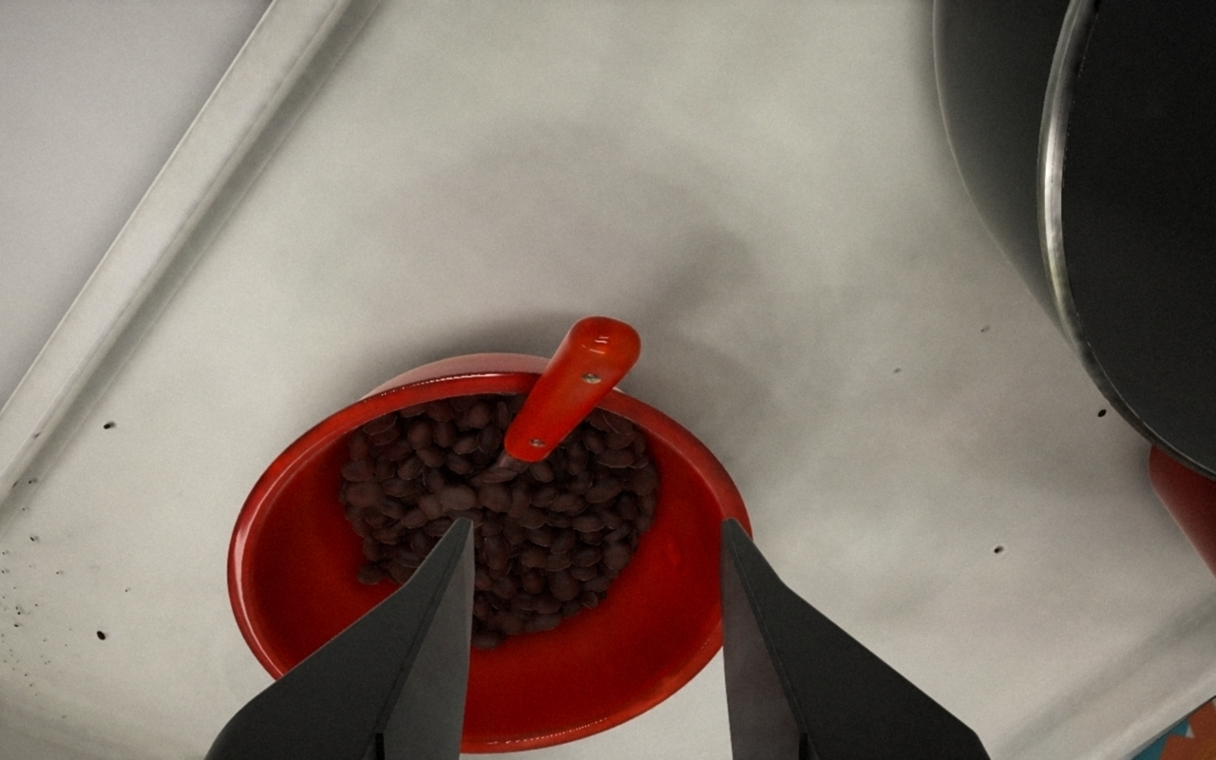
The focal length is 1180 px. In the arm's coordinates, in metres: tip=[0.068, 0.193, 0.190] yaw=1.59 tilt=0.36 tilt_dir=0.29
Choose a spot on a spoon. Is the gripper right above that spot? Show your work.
Spoon: at (572, 385)
Where the gripper would land: (546, 158)
Gap right in the picture ≈ 0.002 m
Gap up in the picture ≈ -0.021 m
Picture right, in the arm's axes = (cos(yaw), sin(yaw)) = (cos(1.59), sin(1.59)) = (-0.019, 1.000)
Picture up, in the arm's axes = (-sin(yaw), cos(yaw)) = (-1.000, -0.019)
Move = gap right · picture right + gap up · picture up = 0.002 · (-0.019, 1.000) + (-0.021) · (-1.000, -0.019) = (0.021, 0.002) m
Goal = tip + move = (0.068, 0.193) + (0.021, 0.002) = (0.089, 0.195) m
Distance to move = √(0.021² + 0.002²) = 0.021 m
Lined up (within 0.02 m)? 0.021 ≥ 0.02, so no
